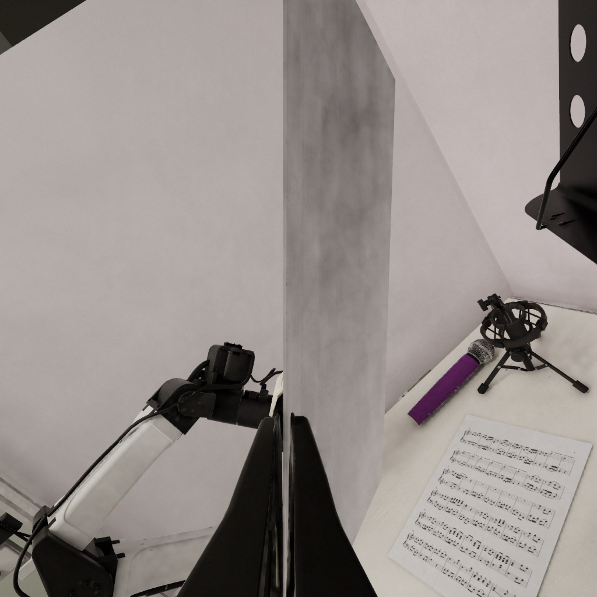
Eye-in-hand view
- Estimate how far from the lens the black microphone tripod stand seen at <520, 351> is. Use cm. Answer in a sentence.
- From the viewpoint of this photo, the black microphone tripod stand seen at <520, 351> is 72cm away.
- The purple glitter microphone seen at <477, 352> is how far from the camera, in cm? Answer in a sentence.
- Measured from the camera, the purple glitter microphone seen at <477, 352> is 83cm away.
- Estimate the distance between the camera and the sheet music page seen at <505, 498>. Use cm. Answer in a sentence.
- From where the picture was taken, the sheet music page seen at <505, 498> is about 60cm away.
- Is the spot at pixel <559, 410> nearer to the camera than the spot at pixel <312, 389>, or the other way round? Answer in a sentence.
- Weighing the spot at pixel <312, 389> against the spot at pixel <559, 410> for camera distance, the nearer is the spot at pixel <312, 389>.
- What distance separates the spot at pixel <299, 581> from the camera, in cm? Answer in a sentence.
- Relative to the camera, the spot at pixel <299, 581> sits at a depth of 6cm.
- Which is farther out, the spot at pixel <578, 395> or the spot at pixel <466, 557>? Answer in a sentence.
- Between the spot at pixel <578, 395> and the spot at pixel <466, 557>, the more distant from the lens is the spot at pixel <578, 395>.
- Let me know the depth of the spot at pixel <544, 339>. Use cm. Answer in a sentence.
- Relative to the camera, the spot at pixel <544, 339> sits at a depth of 80cm.
